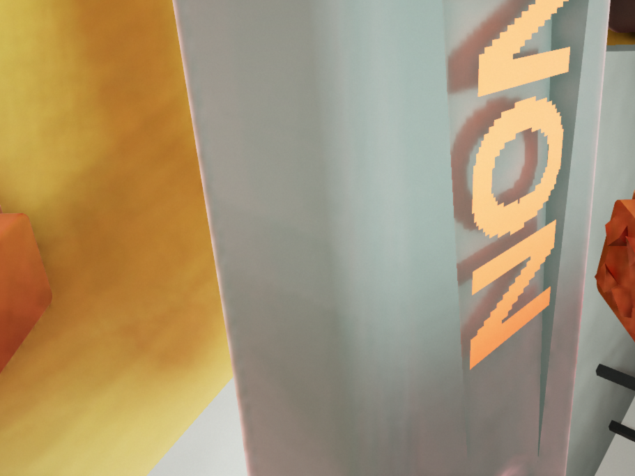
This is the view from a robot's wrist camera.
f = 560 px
left/right shift for the point at column 77, row 401	Left 51 millimetres
the point at column 196, row 212 left or right of hand	Left
wrist image vertical delta from the gripper axis to the point at column 77, row 401	Down 54 millimetres
the point at column 196, row 212 along-axis offset from the gripper tips	55 millimetres
the point at column 77, row 401 along-axis offset from the gripper tips	29 millimetres
